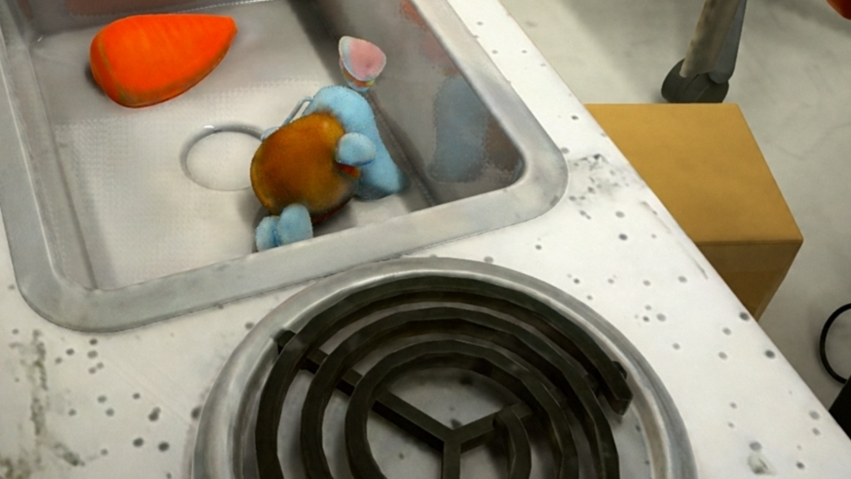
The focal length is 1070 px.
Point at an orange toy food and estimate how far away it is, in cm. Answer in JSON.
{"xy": [138, 69], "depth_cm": 47.8}
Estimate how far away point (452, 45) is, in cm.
42.1
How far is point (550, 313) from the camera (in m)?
0.31
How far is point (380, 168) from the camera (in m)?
0.45
